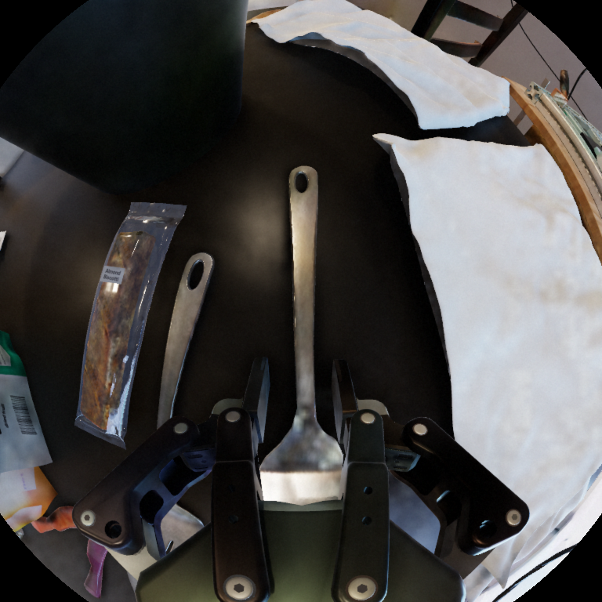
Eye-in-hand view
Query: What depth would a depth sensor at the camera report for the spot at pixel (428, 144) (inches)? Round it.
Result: 6 inches
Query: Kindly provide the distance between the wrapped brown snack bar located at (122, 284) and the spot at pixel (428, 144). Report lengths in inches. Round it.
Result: 9 inches
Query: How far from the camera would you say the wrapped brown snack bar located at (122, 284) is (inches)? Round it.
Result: 5 inches
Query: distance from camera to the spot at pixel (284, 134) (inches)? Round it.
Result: 7 inches
